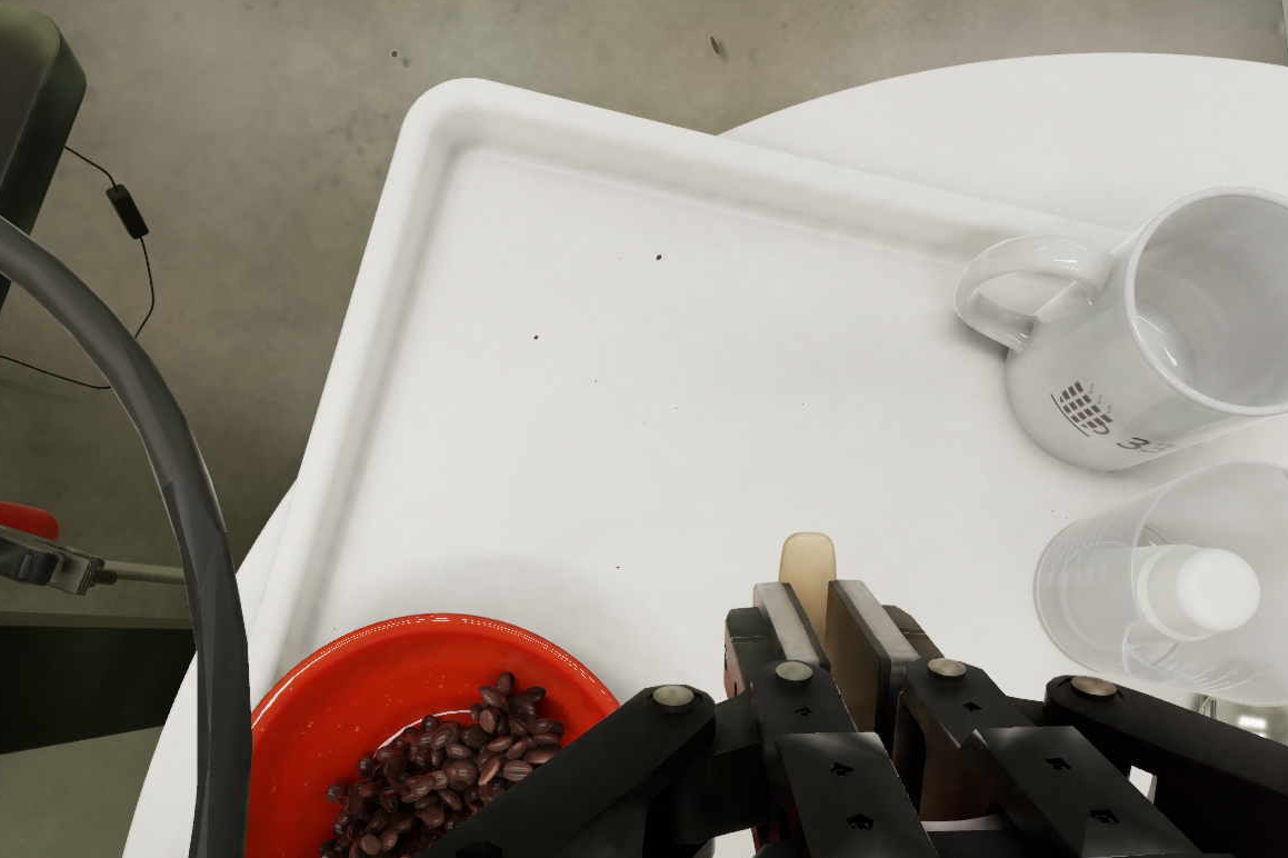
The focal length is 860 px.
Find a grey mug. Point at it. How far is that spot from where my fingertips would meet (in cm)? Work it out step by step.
Where the fingertips would meet: pixel (802, 629), depth ≈ 17.1 cm
Grey mug: pixel (1156, 309), depth ≈ 37.3 cm
Forward = object depth - fingertip depth = 37.3 - 17.1 = 20.2 cm
Right of the fingertips ≈ 19.6 cm
Down from the fingertips ≈ -11.5 cm
Straight-line distance = √(forward² + right² + down²) = √(20.2² + 19.6² + (-11.5)²) = 30.4 cm
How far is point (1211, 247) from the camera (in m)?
0.325
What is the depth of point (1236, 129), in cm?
40.4
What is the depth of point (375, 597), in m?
0.369
